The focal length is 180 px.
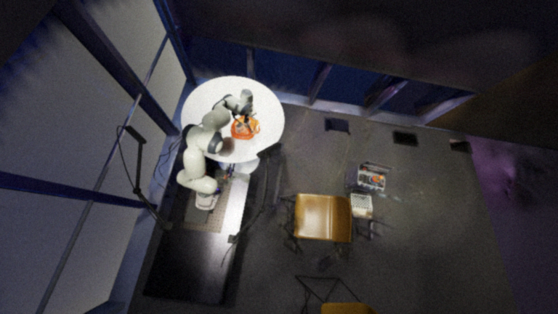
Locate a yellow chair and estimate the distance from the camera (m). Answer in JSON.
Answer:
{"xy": [323, 218], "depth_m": 1.809}

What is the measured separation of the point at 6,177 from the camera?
0.854 metres

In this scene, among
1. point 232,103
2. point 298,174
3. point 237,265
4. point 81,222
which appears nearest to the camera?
point 232,103

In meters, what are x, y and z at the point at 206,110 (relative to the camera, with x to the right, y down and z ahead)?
(-0.644, -0.418, 1.637)

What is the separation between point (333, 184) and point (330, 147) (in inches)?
23.29

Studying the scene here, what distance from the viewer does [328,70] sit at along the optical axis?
2.400m

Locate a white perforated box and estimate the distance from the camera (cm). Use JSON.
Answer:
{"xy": [358, 199], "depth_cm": 263.6}

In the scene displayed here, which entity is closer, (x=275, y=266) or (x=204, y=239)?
(x=204, y=239)

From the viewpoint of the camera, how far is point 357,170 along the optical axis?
2.471m

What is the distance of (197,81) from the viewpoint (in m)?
2.942

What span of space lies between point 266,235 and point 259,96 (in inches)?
65.69

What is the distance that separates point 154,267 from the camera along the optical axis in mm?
1296

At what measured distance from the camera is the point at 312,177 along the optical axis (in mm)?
2681

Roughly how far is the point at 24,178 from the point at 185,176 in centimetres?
75.0

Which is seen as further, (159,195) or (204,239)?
(159,195)

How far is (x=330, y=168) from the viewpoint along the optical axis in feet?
9.106

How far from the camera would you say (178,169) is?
2443 millimetres

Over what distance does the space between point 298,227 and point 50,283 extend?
5.767ft

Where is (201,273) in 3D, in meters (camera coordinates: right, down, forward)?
(-0.557, 0.840, 1.324)
